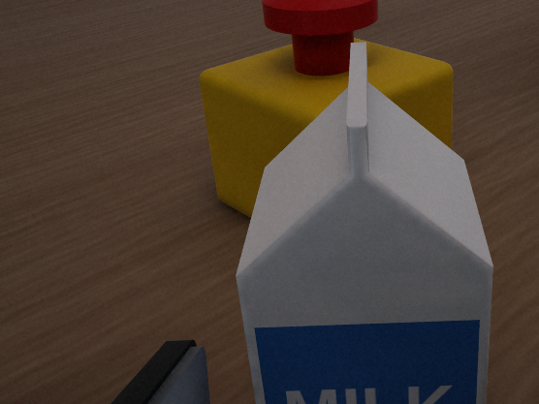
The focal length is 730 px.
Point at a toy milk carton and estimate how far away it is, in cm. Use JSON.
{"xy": [373, 193], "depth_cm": 11.1}
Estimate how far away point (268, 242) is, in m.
0.118
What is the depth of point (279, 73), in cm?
26.0
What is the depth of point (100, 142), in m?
0.351
